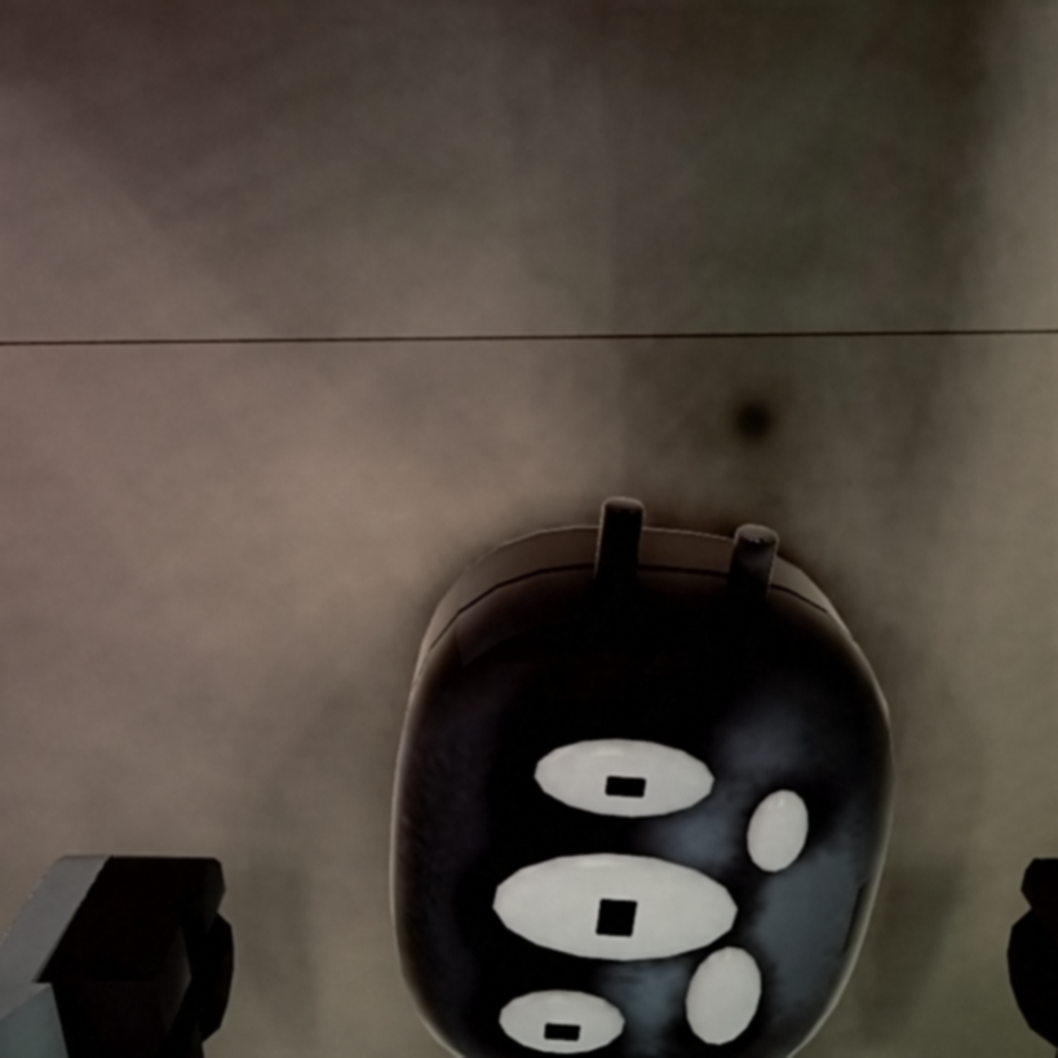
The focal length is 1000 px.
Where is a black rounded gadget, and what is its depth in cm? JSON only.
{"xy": [736, 779], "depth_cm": 9.8}
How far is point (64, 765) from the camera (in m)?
0.132
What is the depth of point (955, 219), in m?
0.107
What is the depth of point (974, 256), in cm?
10.8
